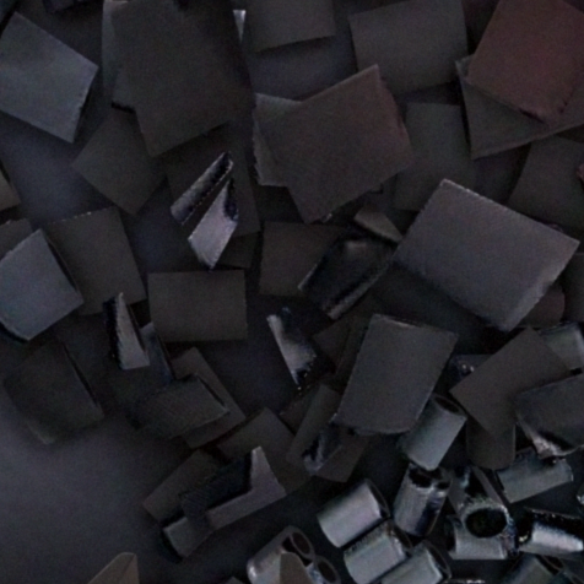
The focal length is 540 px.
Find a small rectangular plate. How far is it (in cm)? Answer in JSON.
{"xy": [333, 272], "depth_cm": 14.1}
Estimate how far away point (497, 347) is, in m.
0.156
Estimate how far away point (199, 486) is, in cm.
15.7
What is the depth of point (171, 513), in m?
0.164
